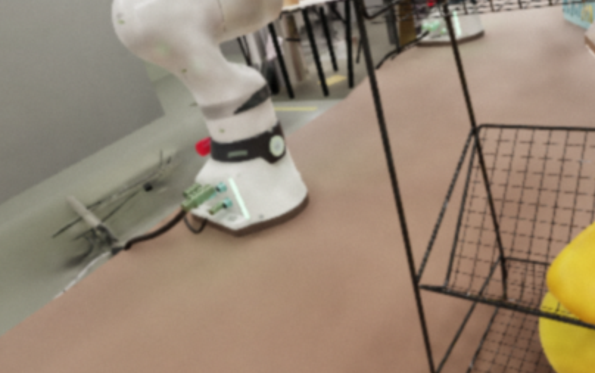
Operator: In terms of distance to the camera, which is greater: pixel (461, 96) or pixel (441, 34)?
Robot: pixel (441, 34)
Operator: Camera distance of pixel (165, 248)?
Robot: 86.1 cm
Operator: How far away does pixel (442, 129) sit from the point where this was shot?
Robot: 98.4 cm
Operator: Pixel (461, 16) vs pixel (479, 114), which is nearer the lens?
Robot: pixel (479, 114)
Operator: What's the distance from my viewpoint to pixel (165, 298)?
Robot: 72.6 cm
Operator: Based on this photo, what's the distance between pixel (461, 16) and pixel (441, 34)?
Robot: 8.9 cm
